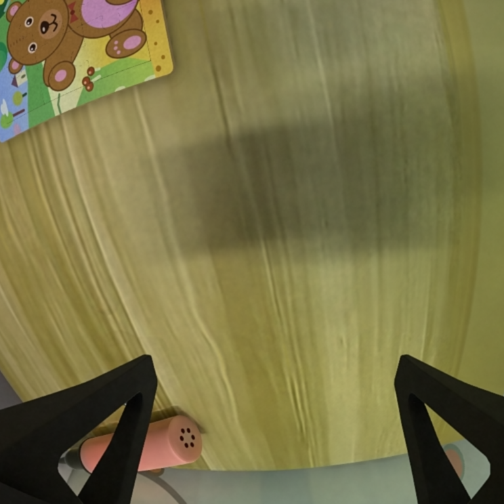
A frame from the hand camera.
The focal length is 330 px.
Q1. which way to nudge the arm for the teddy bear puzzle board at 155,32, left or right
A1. left

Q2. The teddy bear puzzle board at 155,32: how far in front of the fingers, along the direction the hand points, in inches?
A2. 3.8 inches

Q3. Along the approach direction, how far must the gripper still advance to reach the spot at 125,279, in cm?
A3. 11.6 centimeters

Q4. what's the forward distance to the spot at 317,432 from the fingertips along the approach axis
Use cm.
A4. 12.5 centimeters

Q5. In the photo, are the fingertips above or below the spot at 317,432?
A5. above

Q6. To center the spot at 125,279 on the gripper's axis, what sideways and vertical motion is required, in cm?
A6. left 11.2 centimeters, down 2.1 centimeters

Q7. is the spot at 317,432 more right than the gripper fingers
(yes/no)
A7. yes

